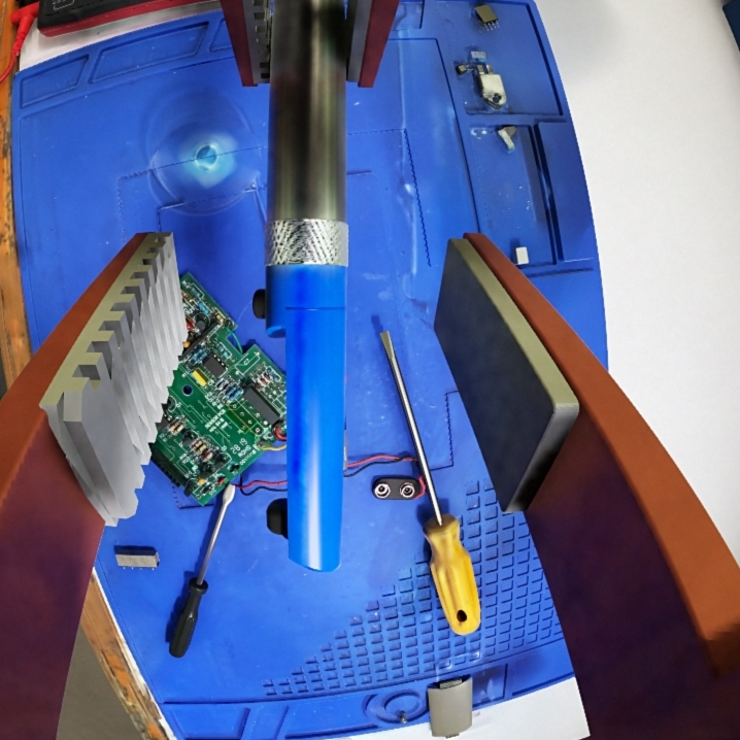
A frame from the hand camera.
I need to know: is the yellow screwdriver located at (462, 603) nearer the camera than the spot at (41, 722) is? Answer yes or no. no
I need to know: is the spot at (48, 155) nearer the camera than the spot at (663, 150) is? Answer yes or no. yes
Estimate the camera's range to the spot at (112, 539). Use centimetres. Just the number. 21.0
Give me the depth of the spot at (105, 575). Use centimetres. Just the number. 21.3
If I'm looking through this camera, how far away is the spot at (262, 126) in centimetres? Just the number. 19.0
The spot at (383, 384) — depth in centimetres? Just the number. 21.7
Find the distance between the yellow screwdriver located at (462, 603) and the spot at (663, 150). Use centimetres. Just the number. 28.3
